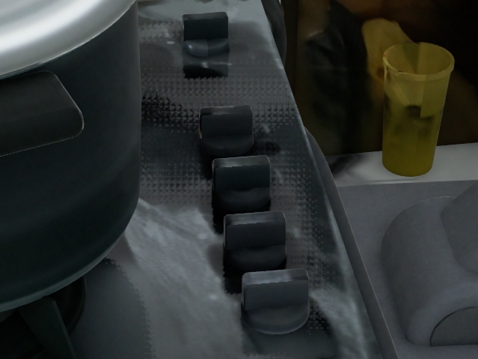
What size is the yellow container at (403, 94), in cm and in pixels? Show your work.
True size ≈ 25.0 cm
Opposite edges: (418, 41), (418, 176)
Apparent size = 176 − 41 = 135 px
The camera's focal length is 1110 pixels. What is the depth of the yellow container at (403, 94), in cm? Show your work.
Distance = focal length × true size / apparent size = 1110 × 25.0 / 135 = 205.6 cm
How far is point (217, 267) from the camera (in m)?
0.654
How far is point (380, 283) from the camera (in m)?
1.450
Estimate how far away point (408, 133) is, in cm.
204.2
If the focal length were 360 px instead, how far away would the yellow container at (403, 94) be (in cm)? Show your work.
Distance = focal length × true size / apparent size = 360 × 25.0 / 135 = 66.7 cm
